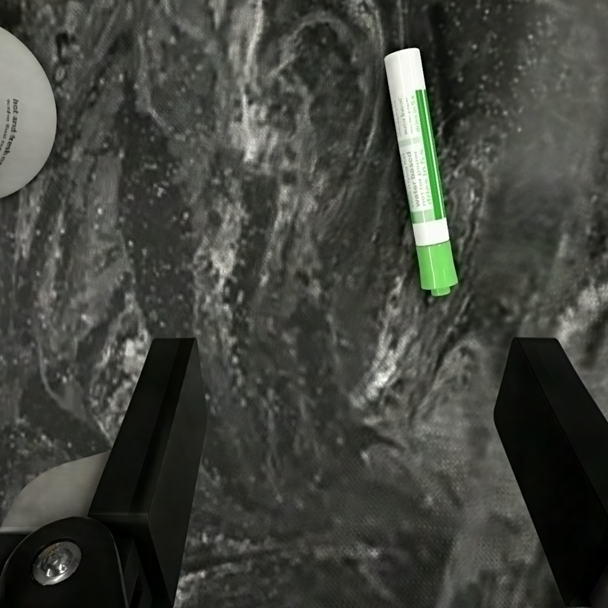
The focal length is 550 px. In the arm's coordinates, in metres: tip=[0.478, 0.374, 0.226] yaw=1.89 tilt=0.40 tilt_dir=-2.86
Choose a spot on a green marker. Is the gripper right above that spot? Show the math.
Green marker: pixel (412, 111)
Going straight down, the gripper lands at: (314, 254)
Gap right in the image ≈ 0.045 m
Gap up in the image ≈ 0.070 m
Image right, in the arm's axes = (cos(yaw), sin(yaw)) = (cos(1.89), sin(1.89)) = (-0.314, 0.949)
Image up, in the arm's axes = (-sin(yaw), cos(yaw)) = (-0.949, -0.314)
Move = gap right · image right + gap up · image up = 0.045 · (-0.314, 0.949) + 0.070 · (-0.949, -0.314) = (-0.081, 0.021) m
Target = tip + move = (0.478, 0.374) + (-0.081, 0.021) = (0.397, 0.395) m
Distance to move = √((-0.081)² + 0.021²) = 0.084 m
Lined up (within 0.02 m)? 0.084 ≥ 0.02, so no
